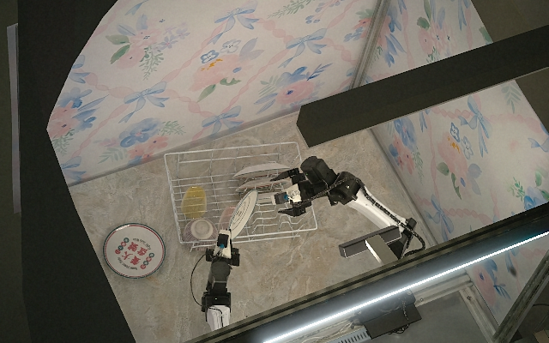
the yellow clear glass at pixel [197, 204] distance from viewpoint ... 4.72 metres
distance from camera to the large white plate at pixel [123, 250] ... 4.71 metres
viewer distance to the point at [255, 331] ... 3.62 metres
